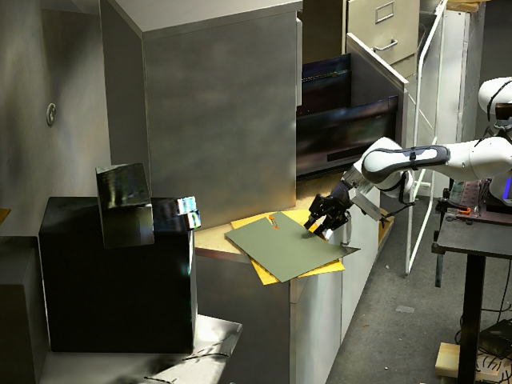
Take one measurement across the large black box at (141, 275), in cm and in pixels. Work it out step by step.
Actual size ≈ 41.4 cm
Edges: (43, 275), (196, 275)
Apparent size = 196 − 43 = 153 px
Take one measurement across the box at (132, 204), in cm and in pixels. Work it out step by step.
Actual size ≈ 13.4 cm
Edges: (99, 208), (151, 202)
Apparent size = √((151 − 99)² + (208 − 202)²) = 52 px
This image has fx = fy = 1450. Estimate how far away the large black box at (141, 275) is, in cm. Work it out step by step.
Distance from the camera = focal length × actual size ÷ apparent size = 1450 × 41.4 ÷ 153 = 392.4 cm
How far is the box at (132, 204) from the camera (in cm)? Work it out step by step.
Distance from the camera = focal length × actual size ÷ apparent size = 1450 × 13.4 ÷ 52 = 373.7 cm
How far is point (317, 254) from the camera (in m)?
4.15
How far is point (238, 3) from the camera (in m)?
4.03
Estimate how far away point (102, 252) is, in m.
3.87
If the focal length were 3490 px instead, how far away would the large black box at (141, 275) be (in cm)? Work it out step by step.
Distance from the camera = focal length × actual size ÷ apparent size = 3490 × 41.4 ÷ 153 = 944.4 cm
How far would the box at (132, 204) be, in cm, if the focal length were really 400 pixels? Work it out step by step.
Distance from the camera = focal length × actual size ÷ apparent size = 400 × 13.4 ÷ 52 = 103.1 cm
